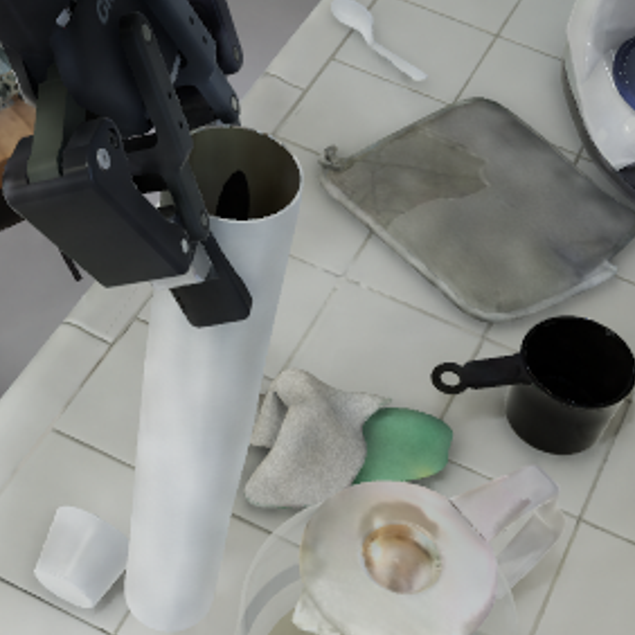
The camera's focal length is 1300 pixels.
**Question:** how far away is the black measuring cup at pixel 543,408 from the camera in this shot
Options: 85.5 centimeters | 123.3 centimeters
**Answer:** 85.5 centimeters

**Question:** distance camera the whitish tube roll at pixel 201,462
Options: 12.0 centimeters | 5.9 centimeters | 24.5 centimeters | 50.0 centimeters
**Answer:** 50.0 centimeters

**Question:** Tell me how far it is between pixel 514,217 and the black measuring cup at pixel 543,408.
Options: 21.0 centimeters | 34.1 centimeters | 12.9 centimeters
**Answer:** 21.0 centimeters

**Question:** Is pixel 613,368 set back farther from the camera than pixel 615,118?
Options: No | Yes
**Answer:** No

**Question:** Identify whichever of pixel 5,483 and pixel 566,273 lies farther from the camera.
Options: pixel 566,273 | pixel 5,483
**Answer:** pixel 566,273

